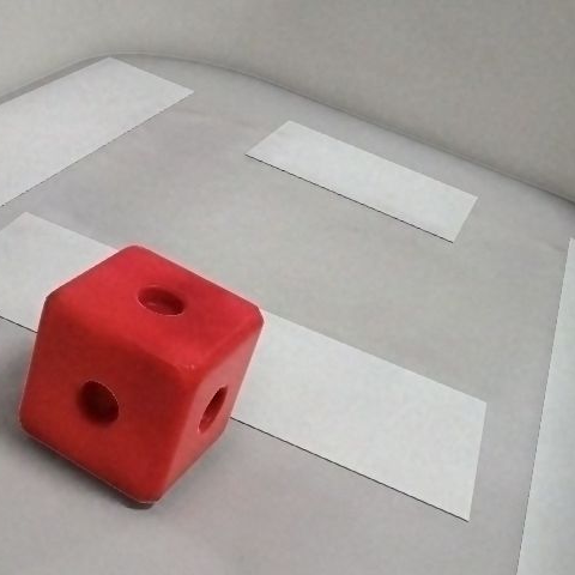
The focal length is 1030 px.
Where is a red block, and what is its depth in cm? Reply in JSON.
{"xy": [181, 351], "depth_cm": 18.2}
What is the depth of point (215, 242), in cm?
29.4
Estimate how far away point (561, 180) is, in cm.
39.3
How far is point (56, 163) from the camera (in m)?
0.31
